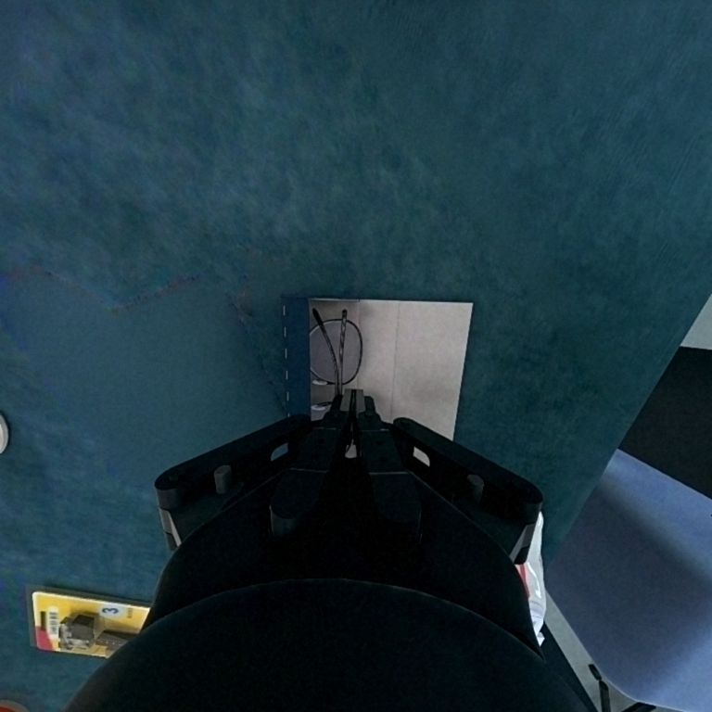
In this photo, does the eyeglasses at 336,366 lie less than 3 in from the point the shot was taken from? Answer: no
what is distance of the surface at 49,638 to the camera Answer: 9.3 in
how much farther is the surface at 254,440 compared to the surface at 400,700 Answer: 2.8 in
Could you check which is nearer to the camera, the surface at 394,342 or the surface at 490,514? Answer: the surface at 490,514
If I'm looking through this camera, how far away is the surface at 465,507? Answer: 2.7 in
